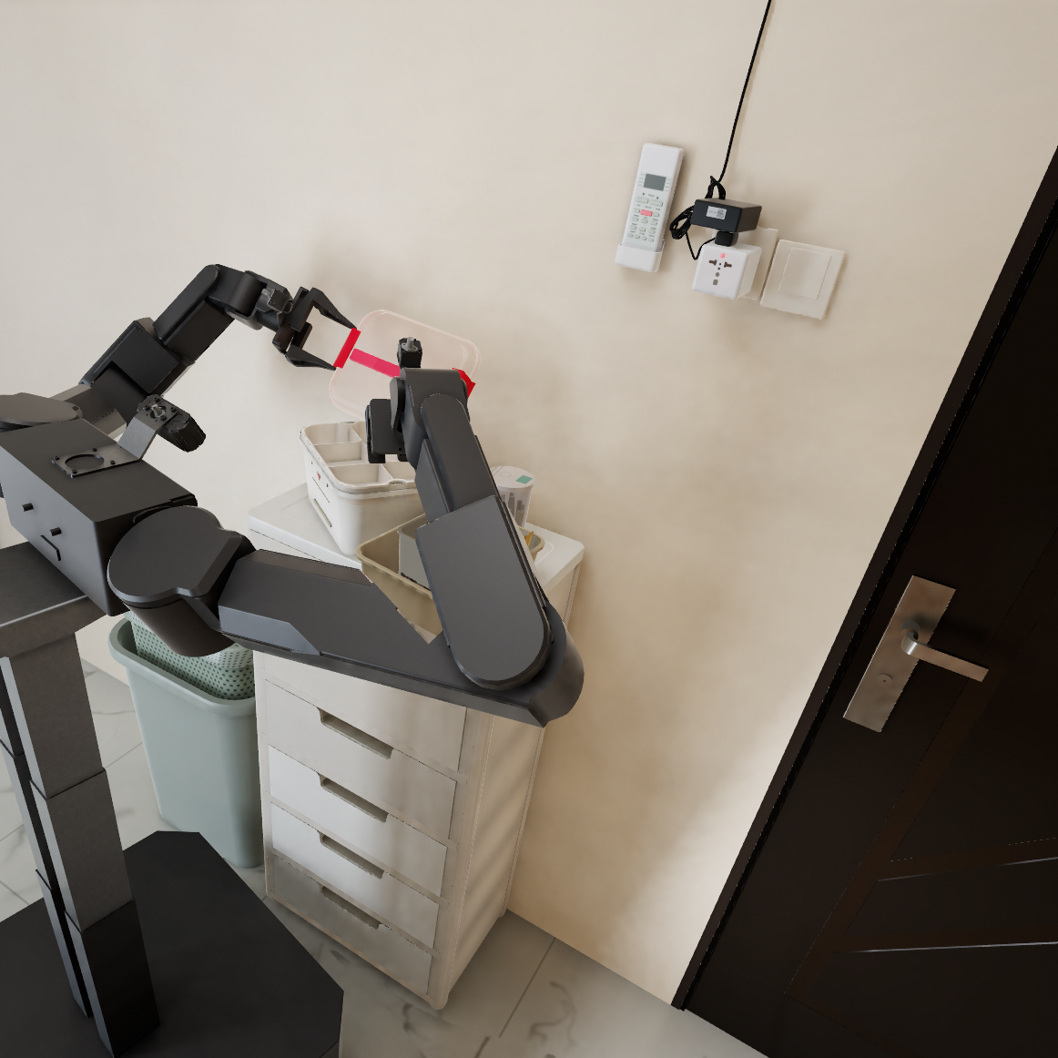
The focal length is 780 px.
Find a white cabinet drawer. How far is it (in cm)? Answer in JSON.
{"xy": [369, 879], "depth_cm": 155.2}
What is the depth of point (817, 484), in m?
1.089
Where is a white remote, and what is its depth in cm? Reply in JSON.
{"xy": [663, 167], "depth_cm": 100.0}
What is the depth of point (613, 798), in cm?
154.0
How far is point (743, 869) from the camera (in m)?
1.447
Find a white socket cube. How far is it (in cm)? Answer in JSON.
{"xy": [734, 269], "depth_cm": 94.9}
